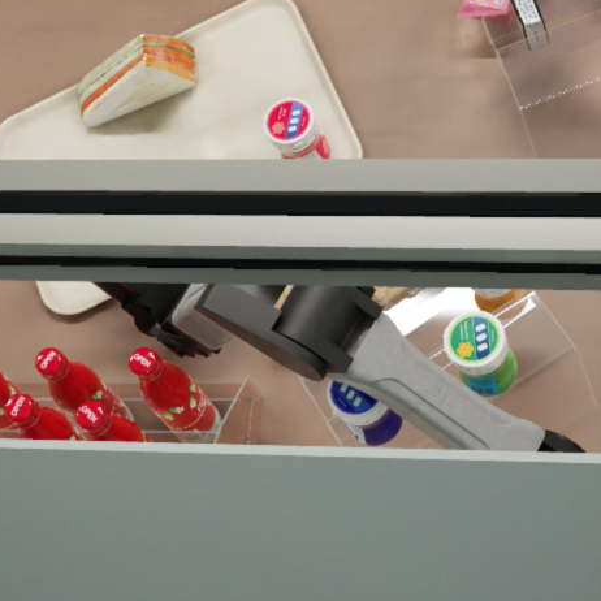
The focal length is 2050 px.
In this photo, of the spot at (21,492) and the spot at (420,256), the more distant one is the spot at (21,492).
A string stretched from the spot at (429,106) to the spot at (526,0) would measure 0.19 m.
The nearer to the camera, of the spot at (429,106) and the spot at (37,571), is the spot at (37,571).
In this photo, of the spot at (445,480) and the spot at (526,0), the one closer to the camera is the spot at (445,480).
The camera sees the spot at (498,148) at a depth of 2.14 m.
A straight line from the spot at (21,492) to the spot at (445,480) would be 0.25 m long.
